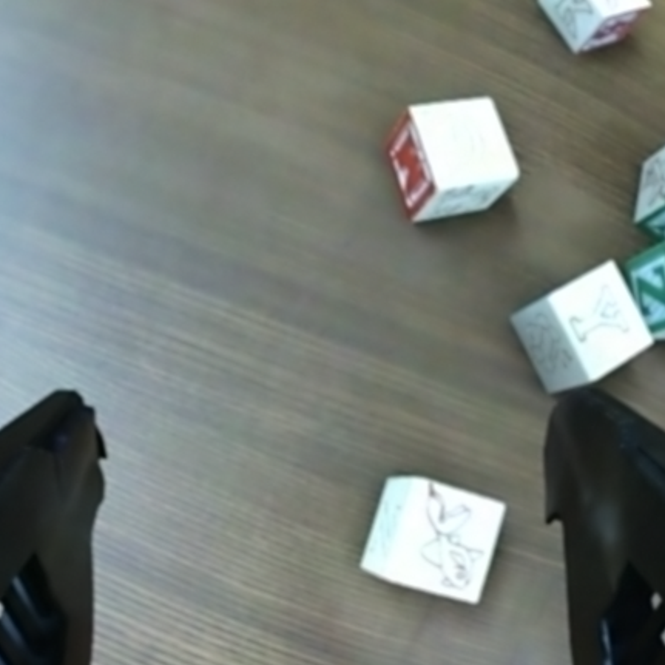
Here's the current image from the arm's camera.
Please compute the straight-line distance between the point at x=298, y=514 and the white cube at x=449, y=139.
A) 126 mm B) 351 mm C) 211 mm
A) 126 mm
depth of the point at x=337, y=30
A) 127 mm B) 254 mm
B) 254 mm
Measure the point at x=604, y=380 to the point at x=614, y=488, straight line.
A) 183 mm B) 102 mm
A) 183 mm
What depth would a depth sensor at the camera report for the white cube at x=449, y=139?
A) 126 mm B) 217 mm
B) 217 mm
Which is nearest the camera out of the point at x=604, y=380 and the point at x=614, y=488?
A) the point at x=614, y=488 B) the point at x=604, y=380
A) the point at x=614, y=488
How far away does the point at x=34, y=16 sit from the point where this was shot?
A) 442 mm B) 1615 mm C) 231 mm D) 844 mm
C) 231 mm
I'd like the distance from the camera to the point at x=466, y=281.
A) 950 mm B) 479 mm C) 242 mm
C) 242 mm
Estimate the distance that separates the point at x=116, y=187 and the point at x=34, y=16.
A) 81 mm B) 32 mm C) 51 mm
A) 81 mm
